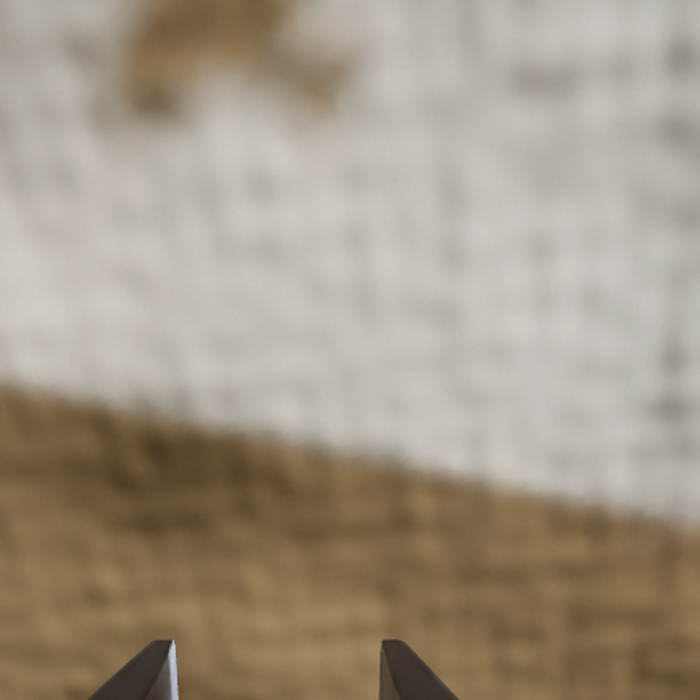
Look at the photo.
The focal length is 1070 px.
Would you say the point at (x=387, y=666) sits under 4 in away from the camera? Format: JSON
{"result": false}
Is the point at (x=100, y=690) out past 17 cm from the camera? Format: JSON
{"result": false}
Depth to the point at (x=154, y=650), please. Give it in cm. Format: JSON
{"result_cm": 13.3}
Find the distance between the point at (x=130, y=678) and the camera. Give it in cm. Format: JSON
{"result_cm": 12.2}
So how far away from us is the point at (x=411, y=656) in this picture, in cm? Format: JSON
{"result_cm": 13.2}
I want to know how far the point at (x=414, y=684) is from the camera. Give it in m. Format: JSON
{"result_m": 0.121}
